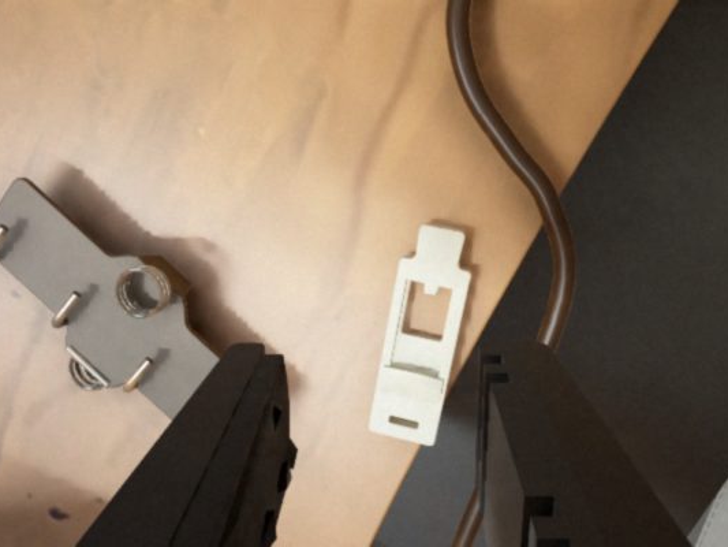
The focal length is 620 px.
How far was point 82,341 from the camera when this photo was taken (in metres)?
0.12

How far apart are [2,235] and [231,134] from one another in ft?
0.14

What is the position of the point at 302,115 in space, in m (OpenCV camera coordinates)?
(-0.010, -0.027, 0.106)

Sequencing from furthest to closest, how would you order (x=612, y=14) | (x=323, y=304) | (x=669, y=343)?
(x=669, y=343) > (x=323, y=304) > (x=612, y=14)

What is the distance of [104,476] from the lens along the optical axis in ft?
0.43

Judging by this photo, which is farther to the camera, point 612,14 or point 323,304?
point 323,304

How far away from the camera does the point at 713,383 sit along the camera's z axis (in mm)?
372

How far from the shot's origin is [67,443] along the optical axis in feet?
0.43

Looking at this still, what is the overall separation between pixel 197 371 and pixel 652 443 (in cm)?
36.1

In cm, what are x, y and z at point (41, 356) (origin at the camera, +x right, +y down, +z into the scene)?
(-6.5, 1.7, 12.8)

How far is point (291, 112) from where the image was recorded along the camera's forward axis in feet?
0.35

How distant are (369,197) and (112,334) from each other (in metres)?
0.05

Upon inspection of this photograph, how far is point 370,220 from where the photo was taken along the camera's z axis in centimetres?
10.7

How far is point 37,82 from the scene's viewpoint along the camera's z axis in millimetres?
114

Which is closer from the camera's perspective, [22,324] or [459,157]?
[459,157]

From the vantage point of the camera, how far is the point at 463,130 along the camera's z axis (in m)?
0.10

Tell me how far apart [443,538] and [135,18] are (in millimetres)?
410

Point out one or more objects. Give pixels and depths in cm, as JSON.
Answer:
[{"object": "dark brown wire", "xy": [555, 320], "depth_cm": 10.1}, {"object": "grey metal bracket", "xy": [104, 316], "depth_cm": 11.3}]
